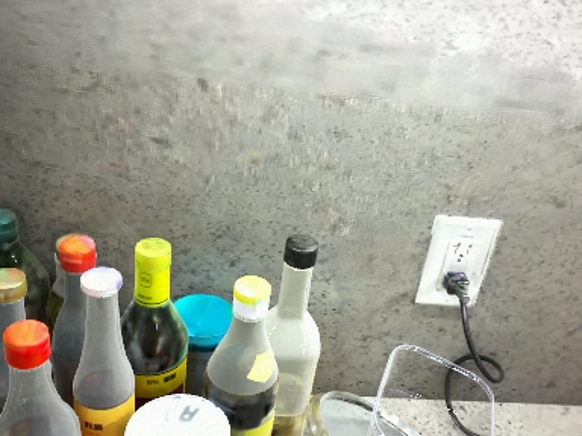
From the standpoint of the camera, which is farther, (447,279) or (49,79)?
(447,279)

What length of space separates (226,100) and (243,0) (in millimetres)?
91

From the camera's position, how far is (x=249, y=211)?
0.658 m

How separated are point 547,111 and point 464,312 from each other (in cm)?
21.7

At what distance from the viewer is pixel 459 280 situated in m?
0.683

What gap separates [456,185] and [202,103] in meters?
0.268

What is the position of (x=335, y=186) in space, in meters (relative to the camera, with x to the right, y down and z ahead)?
(0.045, -0.031, 0.650)

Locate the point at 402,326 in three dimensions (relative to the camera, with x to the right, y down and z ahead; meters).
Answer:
(0.129, 0.125, 0.745)

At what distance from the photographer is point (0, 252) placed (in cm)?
62.7

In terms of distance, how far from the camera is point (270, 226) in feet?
2.194

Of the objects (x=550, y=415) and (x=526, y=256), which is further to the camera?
(x=550, y=415)

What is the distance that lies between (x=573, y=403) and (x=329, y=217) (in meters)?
0.435

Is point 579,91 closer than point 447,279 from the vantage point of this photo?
Yes

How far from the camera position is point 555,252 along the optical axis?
706 mm

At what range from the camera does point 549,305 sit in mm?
743

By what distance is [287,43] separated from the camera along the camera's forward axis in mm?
576

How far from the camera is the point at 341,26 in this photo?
1.873 ft
